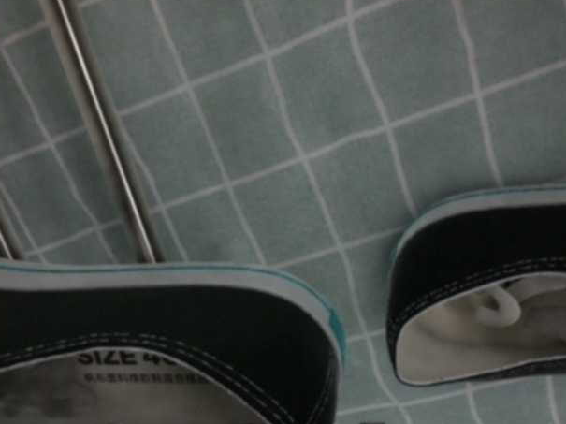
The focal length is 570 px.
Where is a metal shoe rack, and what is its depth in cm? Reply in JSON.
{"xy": [111, 155], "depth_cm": 20.4}
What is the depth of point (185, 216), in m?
0.289
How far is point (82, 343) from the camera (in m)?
0.157
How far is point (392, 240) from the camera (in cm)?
27.6
